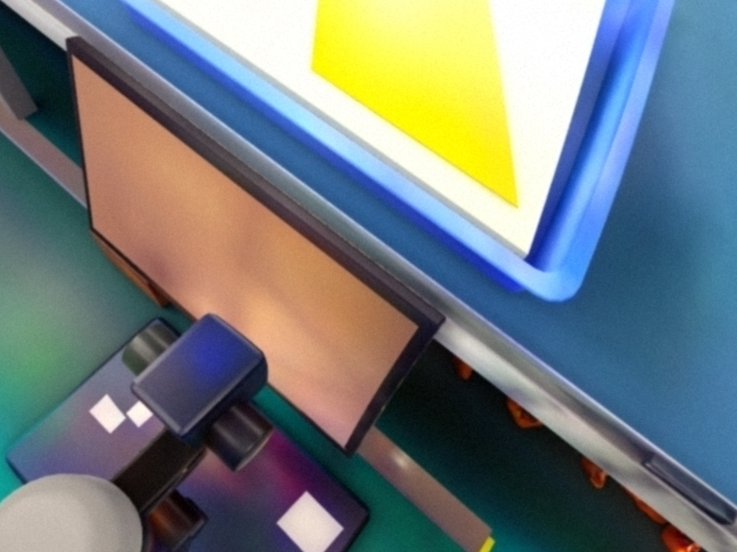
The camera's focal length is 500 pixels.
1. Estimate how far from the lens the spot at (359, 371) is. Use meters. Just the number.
0.463
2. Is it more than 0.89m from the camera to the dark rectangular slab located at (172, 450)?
No
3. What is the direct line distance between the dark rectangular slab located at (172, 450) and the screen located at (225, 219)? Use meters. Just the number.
0.201
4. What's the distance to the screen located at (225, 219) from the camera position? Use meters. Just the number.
0.455
